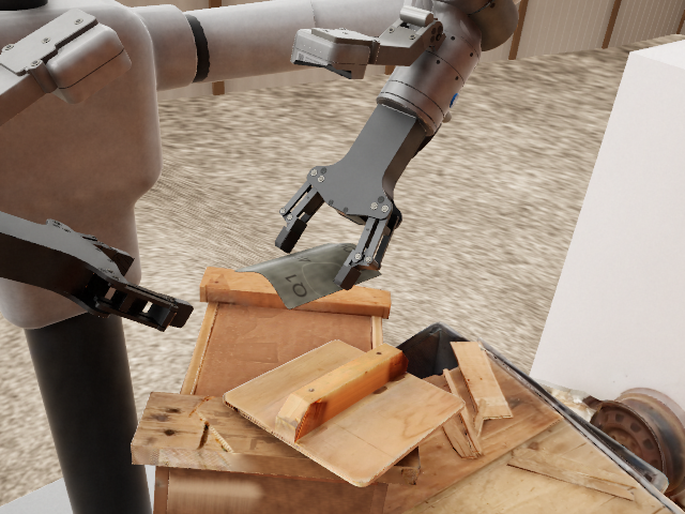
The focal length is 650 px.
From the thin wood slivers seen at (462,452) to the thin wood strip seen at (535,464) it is 8.6 cm.
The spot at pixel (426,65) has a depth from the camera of 52.8 cm.
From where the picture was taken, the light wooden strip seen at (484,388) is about 88.5 cm away.
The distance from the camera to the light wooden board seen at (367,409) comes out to 52.9 cm.
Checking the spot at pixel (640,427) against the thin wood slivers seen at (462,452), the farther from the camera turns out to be the spot at pixel (640,427).
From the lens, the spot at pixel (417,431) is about 50.9 cm away.
